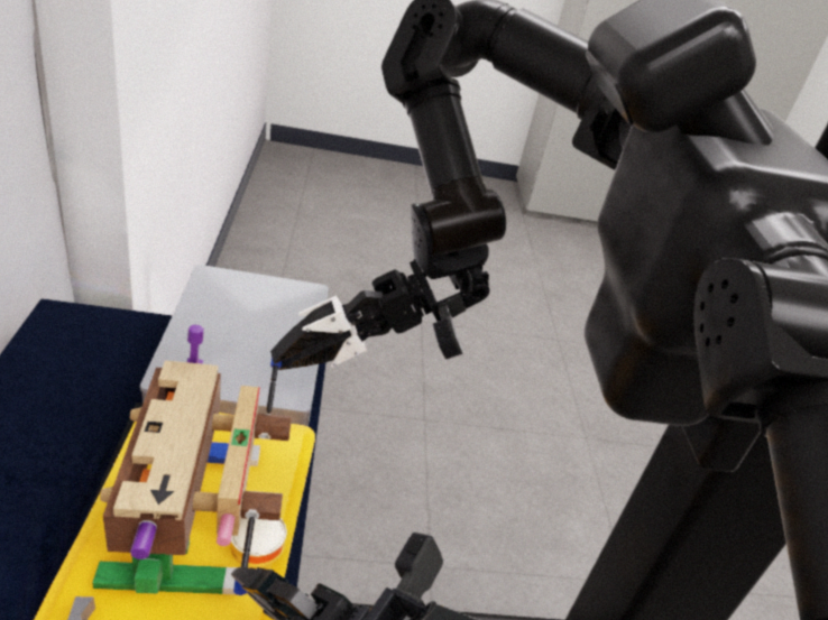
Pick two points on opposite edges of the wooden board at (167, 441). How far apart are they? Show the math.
Physical size ~ 7.6 cm
Edges: (139, 434), (198, 449)
Size in pixels = sqrt((198 - 139)**2 + (449 - 434)**2) = 61 px
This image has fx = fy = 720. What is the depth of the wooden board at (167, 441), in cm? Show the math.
Distance from the camera = focal length * physical size / size in pixels = 720 * 7.6 / 61 = 89.7 cm
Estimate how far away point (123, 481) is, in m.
0.832
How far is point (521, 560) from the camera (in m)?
2.144
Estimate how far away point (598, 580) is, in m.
1.194
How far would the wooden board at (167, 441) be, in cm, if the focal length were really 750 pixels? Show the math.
Distance from the camera = focal length * physical size / size in pixels = 750 * 7.6 / 61 = 93.4 cm
